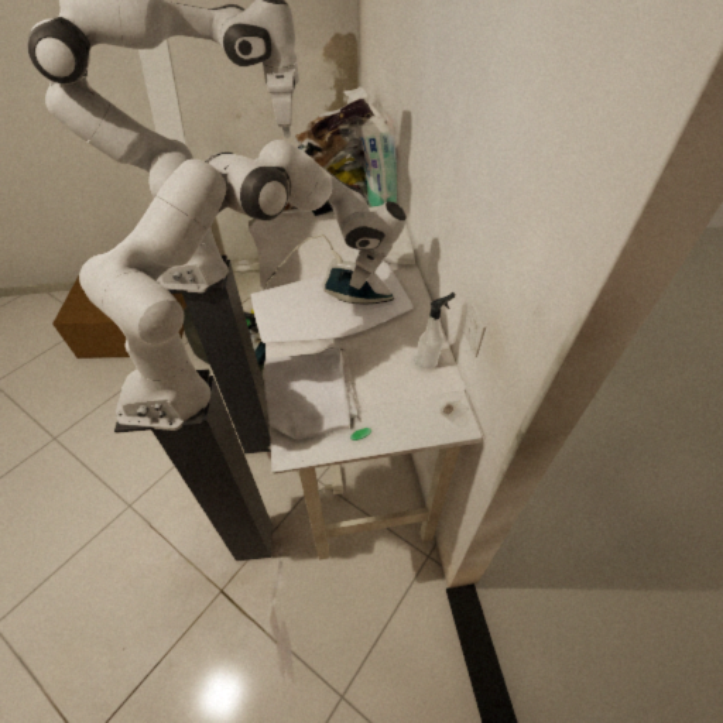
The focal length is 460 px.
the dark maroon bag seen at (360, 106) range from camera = 1.8 metres
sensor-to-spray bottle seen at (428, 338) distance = 1.3 metres
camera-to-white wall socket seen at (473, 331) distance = 1.2 metres
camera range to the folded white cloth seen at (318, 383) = 1.3 metres
